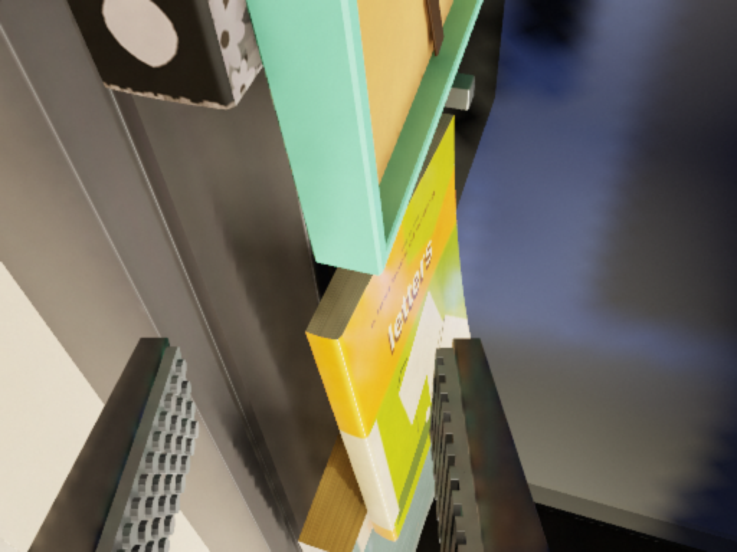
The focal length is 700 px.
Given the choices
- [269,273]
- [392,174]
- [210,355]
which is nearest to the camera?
[392,174]

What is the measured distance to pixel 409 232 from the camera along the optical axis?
0.249 metres

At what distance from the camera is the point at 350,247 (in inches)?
6.19

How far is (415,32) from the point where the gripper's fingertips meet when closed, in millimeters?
96

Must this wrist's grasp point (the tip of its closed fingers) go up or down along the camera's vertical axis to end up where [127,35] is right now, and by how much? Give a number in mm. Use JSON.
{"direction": "up", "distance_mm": 57}

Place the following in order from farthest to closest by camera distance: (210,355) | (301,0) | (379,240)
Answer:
(210,355), (379,240), (301,0)

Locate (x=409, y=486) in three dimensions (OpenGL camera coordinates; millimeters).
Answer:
(19, -96, -321)

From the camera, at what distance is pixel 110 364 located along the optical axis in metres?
0.293

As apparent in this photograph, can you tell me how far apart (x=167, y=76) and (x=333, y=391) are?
141 millimetres

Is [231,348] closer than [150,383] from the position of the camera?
No

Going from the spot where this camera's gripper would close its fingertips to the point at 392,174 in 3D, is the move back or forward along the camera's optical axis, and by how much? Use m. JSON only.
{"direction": "forward", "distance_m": 0.047}

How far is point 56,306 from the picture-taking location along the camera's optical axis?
0.267m

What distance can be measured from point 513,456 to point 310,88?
0.068m

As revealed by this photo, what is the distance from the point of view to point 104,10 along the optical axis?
0.343ft

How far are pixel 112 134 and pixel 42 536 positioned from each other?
14.4cm

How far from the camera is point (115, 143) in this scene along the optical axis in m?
0.209

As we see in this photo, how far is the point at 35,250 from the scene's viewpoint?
0.238m

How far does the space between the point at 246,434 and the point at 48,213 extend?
0.600ft

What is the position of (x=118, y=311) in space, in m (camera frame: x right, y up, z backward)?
(-0.090, -0.013, -0.252)

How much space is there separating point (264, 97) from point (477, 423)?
11.9 cm

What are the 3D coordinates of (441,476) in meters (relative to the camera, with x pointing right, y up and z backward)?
(0.011, -0.032, -0.111)

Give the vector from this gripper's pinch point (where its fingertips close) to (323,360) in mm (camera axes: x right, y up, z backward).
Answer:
(-4, -5, -91)

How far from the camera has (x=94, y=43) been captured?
0.364ft

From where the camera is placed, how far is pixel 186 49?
0.106 m

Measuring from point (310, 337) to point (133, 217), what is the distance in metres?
0.071

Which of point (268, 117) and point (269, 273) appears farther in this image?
point (269, 273)
